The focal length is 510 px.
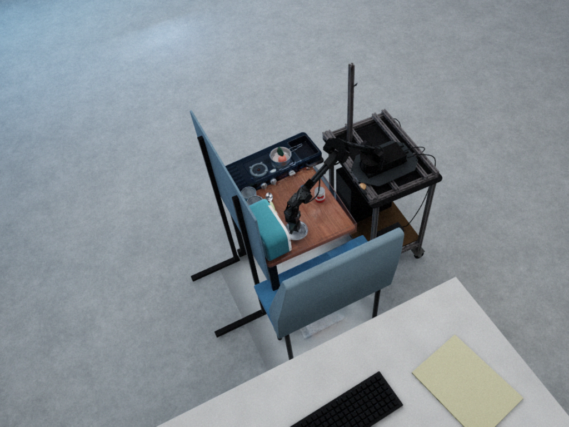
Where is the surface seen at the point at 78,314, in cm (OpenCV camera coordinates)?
(-111.1, 54.7, 276.8)

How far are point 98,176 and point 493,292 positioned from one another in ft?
8.204

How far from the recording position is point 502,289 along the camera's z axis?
2651mm

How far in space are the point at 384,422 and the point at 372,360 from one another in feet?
0.671

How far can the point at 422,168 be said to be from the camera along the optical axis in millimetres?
2248

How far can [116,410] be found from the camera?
8.007 feet

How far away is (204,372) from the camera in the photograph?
8.262 feet

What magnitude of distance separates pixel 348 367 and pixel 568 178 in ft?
6.868

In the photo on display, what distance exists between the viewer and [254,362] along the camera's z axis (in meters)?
2.527

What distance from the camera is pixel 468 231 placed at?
288.3cm

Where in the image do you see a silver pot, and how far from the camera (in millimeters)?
[275, 157], 2328 millimeters

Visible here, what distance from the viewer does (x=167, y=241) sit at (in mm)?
3015

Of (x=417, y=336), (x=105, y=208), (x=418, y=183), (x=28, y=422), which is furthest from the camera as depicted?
(x=105, y=208)

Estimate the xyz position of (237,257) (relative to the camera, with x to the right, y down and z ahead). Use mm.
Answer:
(-262, 247, 2863)

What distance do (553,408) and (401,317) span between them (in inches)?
21.17

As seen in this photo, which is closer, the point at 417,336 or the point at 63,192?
the point at 417,336

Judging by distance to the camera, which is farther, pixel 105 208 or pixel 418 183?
pixel 105 208

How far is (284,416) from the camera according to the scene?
1663 millimetres
